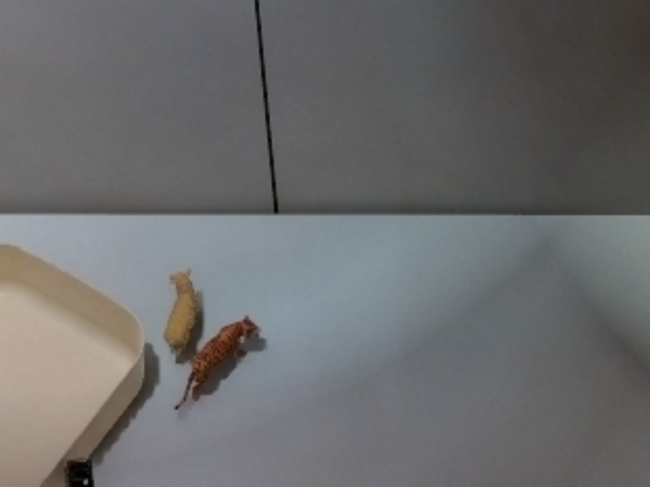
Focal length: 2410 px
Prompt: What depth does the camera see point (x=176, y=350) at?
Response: Approximately 8.6 ft.

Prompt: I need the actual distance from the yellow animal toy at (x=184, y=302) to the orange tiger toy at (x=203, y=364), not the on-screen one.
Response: Approximately 0.3 ft.

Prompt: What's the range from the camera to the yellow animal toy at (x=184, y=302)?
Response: Approximately 8.6 ft.

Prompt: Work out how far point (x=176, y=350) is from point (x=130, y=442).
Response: Approximately 0.4 ft.

